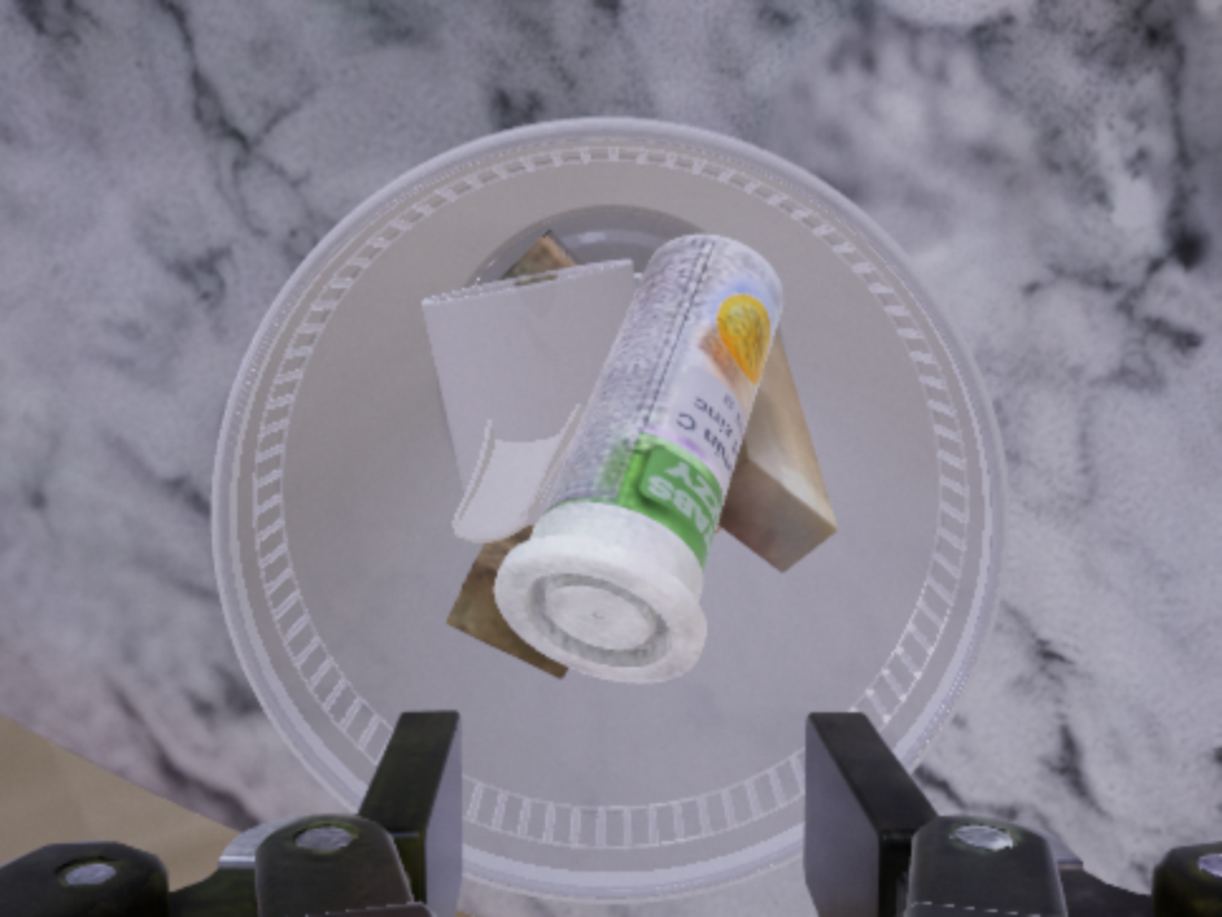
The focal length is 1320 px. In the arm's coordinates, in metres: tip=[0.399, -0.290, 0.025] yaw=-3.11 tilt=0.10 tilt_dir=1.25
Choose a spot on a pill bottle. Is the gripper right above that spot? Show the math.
Pill bottle: pixel (657, 405)
Where the gripper would land: (629, 631)
Gap right in the image ≈ 0.004 m
Gap up in the image ≈ 0.034 m
Image right, in the arm's axes = (cos(yaw), sin(yaw)) = (cos(-3.11), sin(-3.11)) = (-1.000, -0.032)
Image up, in the arm's axes = (-sin(yaw), cos(yaw)) = (0.032, -1.000)
Move = gap right × image right + gap up × image up = 0.004 × (-1.000, -0.032) + 0.034 × (0.032, -1.000) = (-0.003, -0.034) m
New position = tip + move = (0.399, -0.290) + (-0.003, -0.034) = (0.396, -0.324) m
Length of the move = √((-0.003)² + (-0.034)²) = 0.034 m
Lined up (within 0.02 m)? 0.034 ≥ 0.02, so no
